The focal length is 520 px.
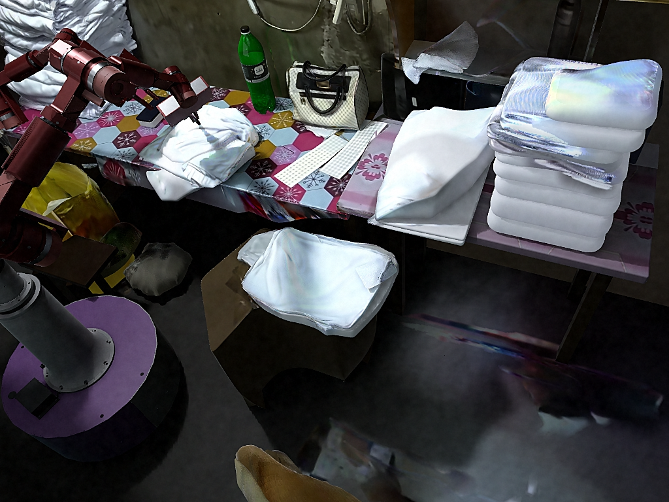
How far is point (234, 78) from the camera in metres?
2.101

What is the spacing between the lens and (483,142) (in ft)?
4.726

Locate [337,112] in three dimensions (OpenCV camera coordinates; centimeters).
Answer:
(1.0, -47.5, 179.9)

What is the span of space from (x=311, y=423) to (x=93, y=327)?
0.899 m

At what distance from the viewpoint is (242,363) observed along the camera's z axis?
1.737 m

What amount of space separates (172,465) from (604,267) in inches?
62.72

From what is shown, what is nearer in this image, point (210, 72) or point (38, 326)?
point (38, 326)

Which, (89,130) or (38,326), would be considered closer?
(38,326)

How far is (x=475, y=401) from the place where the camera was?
1.950 meters

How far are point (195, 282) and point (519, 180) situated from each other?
1.631 meters

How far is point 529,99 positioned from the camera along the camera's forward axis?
3.904 ft

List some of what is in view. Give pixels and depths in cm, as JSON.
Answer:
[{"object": "folded white cloth", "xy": [327, 291], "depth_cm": 162.0}, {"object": "white patterned handbag", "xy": [306, 87], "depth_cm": 179.4}]

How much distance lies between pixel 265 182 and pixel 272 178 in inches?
1.04

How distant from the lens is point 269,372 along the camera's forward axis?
1997 millimetres

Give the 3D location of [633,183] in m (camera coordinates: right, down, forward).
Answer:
(0.864, -0.195, 1.513)

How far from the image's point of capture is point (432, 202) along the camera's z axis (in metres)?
1.417

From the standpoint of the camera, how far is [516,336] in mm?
2097

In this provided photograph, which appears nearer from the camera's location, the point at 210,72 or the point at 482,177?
the point at 482,177
